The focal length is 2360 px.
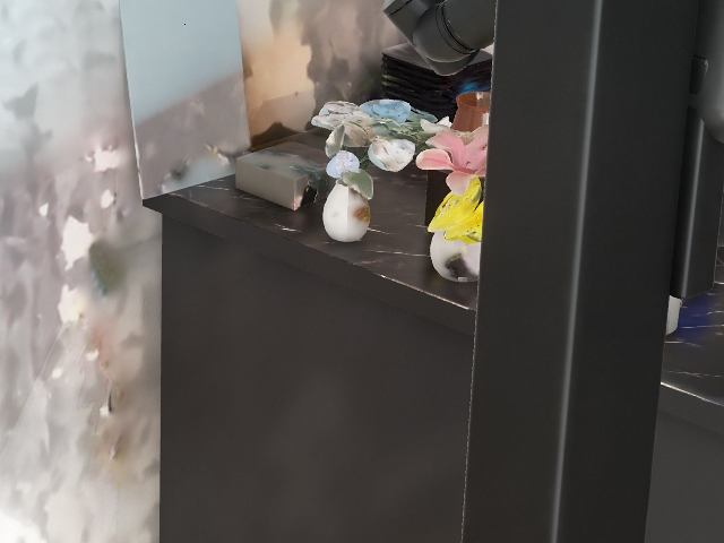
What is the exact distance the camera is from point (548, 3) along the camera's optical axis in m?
2.490

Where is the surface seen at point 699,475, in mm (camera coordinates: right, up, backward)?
(456, -276, -3180)

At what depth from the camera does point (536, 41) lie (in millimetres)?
2515

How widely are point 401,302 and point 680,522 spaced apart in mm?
530

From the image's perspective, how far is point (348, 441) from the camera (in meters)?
3.647

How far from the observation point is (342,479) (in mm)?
3680

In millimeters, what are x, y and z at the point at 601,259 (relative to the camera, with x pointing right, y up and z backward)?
(262, 13, -2580)

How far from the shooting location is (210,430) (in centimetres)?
387.2

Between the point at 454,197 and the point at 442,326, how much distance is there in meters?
0.211

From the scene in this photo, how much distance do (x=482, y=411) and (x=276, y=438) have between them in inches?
42.90

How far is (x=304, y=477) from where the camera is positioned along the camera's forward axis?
374.0cm

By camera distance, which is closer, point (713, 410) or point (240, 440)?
point (713, 410)

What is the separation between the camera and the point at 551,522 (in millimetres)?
2676

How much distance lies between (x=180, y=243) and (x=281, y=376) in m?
0.281

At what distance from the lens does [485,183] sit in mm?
2625

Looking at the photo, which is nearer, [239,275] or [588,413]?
[588,413]

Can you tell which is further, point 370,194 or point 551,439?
point 370,194
